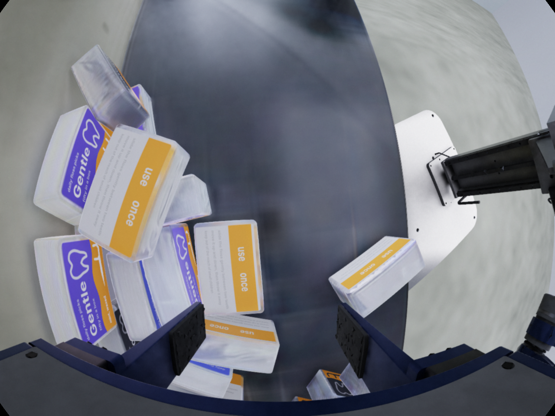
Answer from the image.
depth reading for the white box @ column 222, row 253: 20 centimeters.
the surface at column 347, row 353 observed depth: 11 centimeters.
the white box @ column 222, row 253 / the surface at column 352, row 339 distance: 13 centimeters.
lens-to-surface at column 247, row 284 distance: 20 centimeters.
